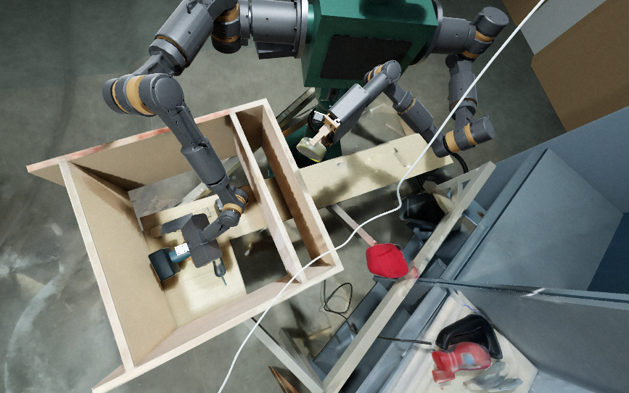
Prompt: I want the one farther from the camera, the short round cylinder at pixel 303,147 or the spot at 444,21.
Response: The spot at 444,21.

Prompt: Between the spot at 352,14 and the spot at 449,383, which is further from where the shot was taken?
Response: The spot at 449,383.

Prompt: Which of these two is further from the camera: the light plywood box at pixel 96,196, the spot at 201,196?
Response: The spot at 201,196.

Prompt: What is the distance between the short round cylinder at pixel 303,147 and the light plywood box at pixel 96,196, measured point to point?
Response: Roughly 22.6 in.

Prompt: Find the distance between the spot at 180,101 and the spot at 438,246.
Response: Roughly 42.3 in.

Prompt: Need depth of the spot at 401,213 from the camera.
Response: Roughly 54.4 in.

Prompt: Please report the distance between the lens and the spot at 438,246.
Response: Roughly 41.5 in.

